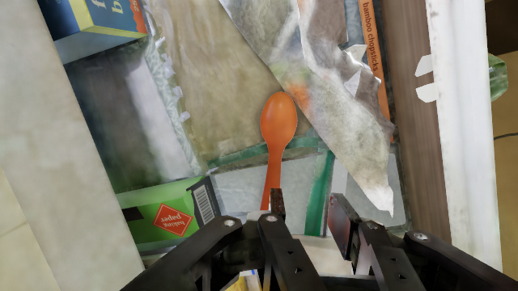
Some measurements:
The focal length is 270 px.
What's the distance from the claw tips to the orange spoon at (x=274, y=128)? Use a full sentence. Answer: The distance separating the orange spoon at (x=274, y=128) from the fingertips is 9.0cm.
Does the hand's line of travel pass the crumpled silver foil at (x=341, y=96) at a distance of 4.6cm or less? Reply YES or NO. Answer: NO.
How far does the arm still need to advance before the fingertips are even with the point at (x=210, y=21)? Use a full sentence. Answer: Along the gripper's pointing direction, the point at (x=210, y=21) lies ahead of the fingertips by 10.0cm.
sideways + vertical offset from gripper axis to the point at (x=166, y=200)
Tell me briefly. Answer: The gripper should go 10.8cm left and 2.3cm down.
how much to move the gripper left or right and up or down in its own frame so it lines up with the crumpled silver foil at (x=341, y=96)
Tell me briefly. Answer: Go 3.5cm right and 6.4cm up.
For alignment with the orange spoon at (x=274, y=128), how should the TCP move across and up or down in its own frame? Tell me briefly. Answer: Move the gripper 1.5cm left and 3.6cm up.
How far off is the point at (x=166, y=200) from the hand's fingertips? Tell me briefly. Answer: Straight-line range from the fingertips to the point at (x=166, y=200): 12.4cm.
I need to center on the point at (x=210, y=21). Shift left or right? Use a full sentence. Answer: Relative to my fingers, the point at (x=210, y=21) is on my left.
